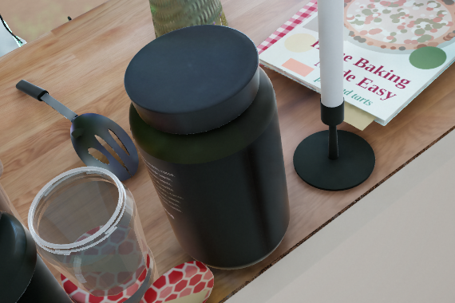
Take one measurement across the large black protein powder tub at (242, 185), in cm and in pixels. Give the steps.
Actual span ≈ 12.0 cm
Edge pixels: (156, 192), (283, 159)
Span in pixels = √((283 − 156)² + (192 − 159)²) = 131 px
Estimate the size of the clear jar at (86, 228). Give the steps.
Actual span ≈ 11.1 cm
Edge pixels: (65, 172), (112, 295)
Span in pixels = √((112 − 65)² + (295 − 172)²) = 132 px
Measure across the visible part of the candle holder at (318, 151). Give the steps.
Actual span ≈ 8.9 cm
Edge pixels: (293, 167), (354, 133)
Span in pixels = √((354 − 293)² + (167 − 133)²) = 70 px
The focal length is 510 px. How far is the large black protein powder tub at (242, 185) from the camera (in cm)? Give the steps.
Distance from the camera = focal length × actual span ÷ span in pixels = 510 × 12.0 ÷ 131 = 46.7 cm
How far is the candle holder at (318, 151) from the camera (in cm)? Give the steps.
Distance from the camera = focal length × actual span ÷ span in pixels = 510 × 8.9 ÷ 70 = 64.8 cm
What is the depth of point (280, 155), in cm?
46.5
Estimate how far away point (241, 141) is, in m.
0.400
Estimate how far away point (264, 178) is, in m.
0.446
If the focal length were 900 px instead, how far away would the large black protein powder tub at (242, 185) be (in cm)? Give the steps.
Distance from the camera = focal length × actual span ÷ span in pixels = 900 × 12.0 ÷ 131 = 82.4 cm
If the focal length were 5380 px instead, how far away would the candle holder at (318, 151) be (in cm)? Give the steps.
Distance from the camera = focal length × actual span ÷ span in pixels = 5380 × 8.9 ÷ 70 = 684.0 cm
